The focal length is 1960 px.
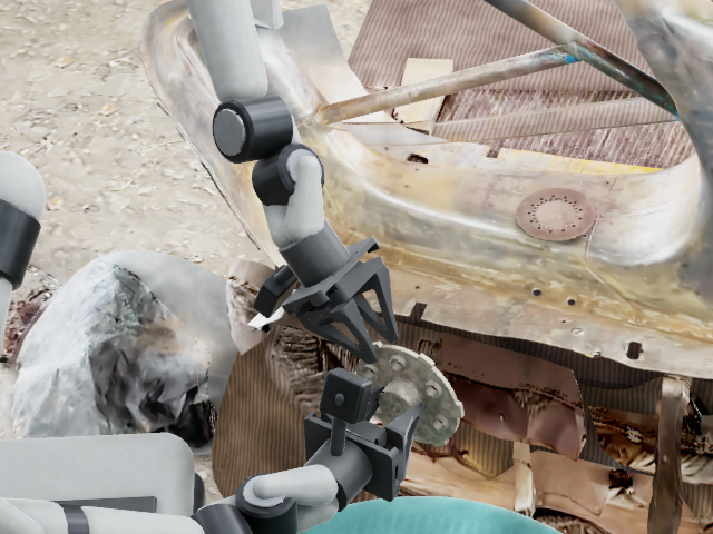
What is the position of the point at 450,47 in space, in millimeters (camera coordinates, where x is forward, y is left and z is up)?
(2694, -129, 302)

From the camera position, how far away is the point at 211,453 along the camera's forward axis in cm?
272.2

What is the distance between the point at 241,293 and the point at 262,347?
0.420ft

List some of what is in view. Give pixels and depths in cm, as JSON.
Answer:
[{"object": "brown perforated disc", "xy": [555, 211], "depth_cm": 230.4}]

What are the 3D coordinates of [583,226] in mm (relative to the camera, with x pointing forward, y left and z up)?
(2280, -263, 47)

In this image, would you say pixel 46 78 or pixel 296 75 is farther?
pixel 46 78

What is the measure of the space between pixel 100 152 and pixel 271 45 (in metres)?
0.992

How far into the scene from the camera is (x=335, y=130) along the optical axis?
2.376 meters

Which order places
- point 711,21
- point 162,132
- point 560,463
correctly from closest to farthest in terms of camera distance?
point 711,21 → point 560,463 → point 162,132

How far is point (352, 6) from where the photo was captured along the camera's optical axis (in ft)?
11.847

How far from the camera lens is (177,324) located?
271.7 cm

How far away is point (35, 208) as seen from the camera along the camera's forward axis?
1.719 m

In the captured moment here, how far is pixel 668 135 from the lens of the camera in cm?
251.4

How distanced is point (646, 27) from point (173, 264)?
3.127 ft

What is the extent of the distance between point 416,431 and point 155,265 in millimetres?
881

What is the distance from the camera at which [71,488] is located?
2410 mm

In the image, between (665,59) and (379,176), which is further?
(379,176)

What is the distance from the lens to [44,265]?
10.046ft
